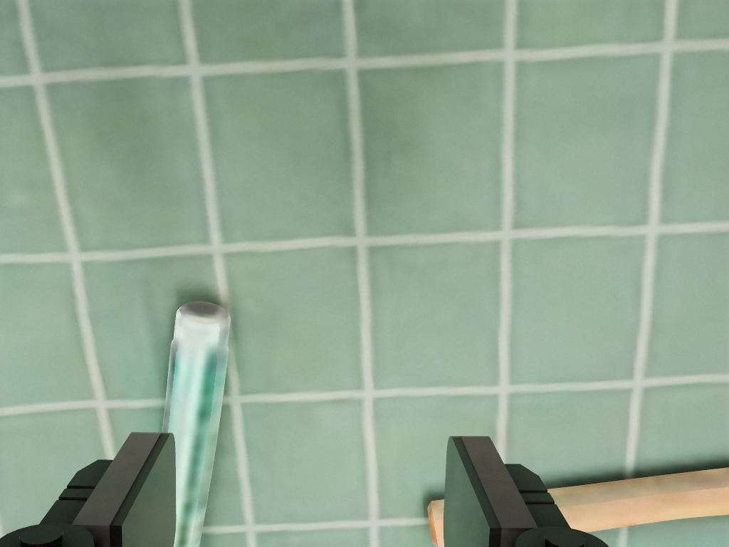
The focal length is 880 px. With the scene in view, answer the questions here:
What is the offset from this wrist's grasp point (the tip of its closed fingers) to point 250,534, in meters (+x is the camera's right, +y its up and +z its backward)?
(-0.026, -0.044, -0.124)

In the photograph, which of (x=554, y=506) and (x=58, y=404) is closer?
(x=554, y=506)

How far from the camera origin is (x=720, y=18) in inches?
8.37

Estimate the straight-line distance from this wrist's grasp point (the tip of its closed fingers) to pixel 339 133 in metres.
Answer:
0.104

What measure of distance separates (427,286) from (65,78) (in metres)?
0.108

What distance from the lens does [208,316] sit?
232 mm

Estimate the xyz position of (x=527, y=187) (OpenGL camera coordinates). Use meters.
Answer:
(0.043, 0.022, -0.229)

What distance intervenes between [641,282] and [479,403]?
0.188ft

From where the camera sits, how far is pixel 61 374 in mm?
251

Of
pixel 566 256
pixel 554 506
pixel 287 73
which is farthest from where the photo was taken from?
pixel 566 256

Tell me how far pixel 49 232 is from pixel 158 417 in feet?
0.205

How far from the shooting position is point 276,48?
215 millimetres

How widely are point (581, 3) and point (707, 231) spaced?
7.1 centimetres

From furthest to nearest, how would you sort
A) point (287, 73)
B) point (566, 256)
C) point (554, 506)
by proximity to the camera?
point (566, 256) > point (287, 73) > point (554, 506)

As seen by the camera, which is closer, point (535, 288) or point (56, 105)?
point (56, 105)

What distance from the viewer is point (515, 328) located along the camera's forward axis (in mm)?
246

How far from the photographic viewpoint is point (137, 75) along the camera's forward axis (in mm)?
217

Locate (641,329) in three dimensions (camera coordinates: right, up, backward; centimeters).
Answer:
(7.8, -1.6, -24.6)

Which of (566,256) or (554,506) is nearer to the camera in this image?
(554,506)

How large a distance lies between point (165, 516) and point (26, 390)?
12.6 centimetres

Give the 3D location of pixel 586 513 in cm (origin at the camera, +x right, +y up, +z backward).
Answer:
(6.5, -7.0, -25.5)

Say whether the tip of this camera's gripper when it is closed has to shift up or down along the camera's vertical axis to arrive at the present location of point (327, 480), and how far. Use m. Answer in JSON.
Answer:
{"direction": "down", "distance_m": 0.025}

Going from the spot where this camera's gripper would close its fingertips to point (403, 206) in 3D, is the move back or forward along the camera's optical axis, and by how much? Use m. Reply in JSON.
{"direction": "forward", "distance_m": 0.081}

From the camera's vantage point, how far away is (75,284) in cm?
24.0

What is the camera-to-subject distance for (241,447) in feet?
0.857

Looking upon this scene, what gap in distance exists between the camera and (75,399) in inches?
10.01

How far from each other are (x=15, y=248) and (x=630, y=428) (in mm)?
182
